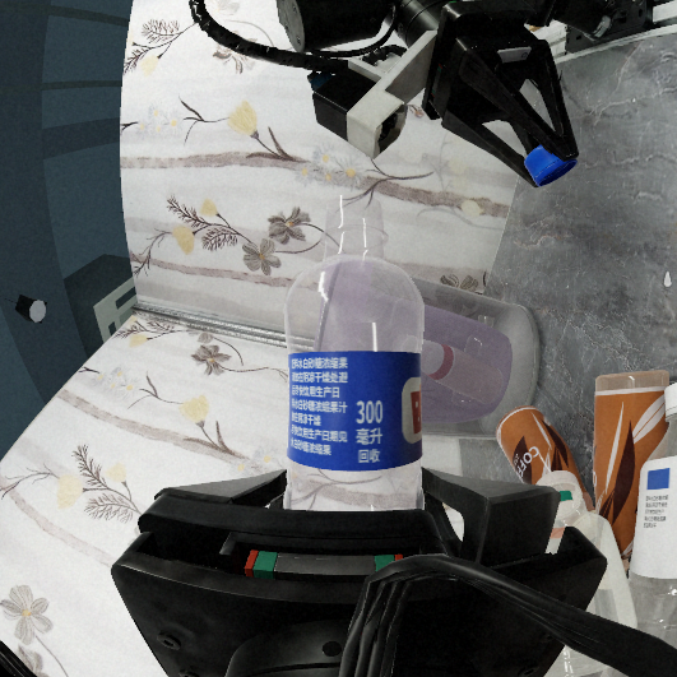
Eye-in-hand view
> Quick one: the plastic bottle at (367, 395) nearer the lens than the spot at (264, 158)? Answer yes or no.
Yes
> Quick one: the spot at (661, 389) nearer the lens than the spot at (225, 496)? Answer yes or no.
No
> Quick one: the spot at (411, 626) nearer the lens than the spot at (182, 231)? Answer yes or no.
Yes
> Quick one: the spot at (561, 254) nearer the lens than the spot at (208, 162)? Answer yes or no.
Yes
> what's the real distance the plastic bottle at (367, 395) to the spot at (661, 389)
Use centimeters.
19.8 centimetres
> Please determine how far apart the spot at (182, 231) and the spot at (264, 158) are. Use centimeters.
29.4 centimetres
